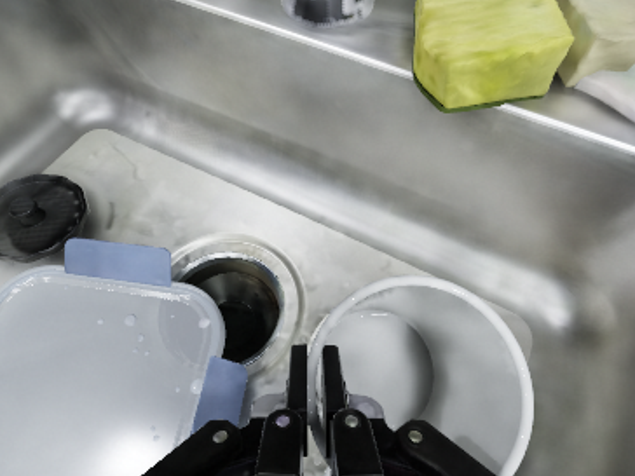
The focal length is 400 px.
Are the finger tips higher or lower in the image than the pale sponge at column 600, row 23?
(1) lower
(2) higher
1
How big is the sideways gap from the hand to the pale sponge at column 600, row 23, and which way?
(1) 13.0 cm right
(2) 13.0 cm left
1
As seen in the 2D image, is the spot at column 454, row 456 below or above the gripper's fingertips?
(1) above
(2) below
2
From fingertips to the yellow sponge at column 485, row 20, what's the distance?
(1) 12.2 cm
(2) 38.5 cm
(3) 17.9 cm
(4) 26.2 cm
3
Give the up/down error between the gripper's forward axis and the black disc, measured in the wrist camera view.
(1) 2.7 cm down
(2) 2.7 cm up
2
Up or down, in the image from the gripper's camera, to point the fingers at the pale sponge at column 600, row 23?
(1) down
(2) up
2
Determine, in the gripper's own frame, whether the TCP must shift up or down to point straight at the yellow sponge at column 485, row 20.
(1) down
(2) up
2
